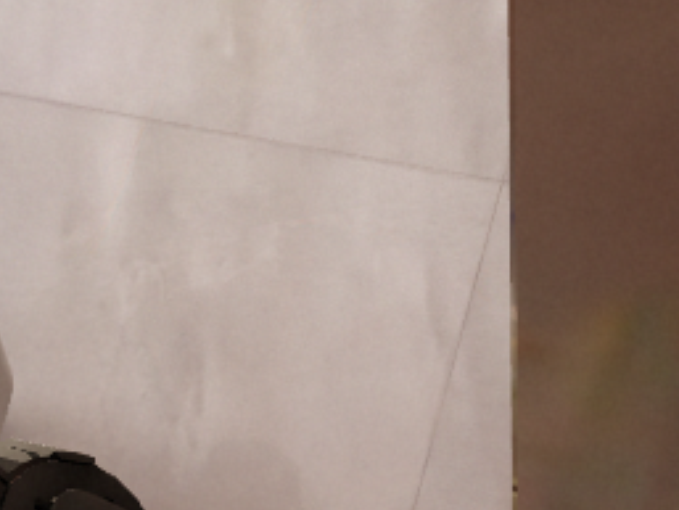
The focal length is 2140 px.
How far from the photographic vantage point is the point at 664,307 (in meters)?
1.157

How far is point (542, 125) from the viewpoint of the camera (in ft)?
3.463

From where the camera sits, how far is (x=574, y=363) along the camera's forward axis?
4.024 feet

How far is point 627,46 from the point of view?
0.991 metres

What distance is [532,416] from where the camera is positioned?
1.287 metres

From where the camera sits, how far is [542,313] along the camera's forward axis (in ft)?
3.912

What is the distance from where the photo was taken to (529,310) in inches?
46.99

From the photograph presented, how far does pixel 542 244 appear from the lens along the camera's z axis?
1.138 meters

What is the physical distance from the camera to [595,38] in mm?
992

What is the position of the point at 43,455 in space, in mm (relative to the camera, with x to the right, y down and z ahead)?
(-102, 70, 749)
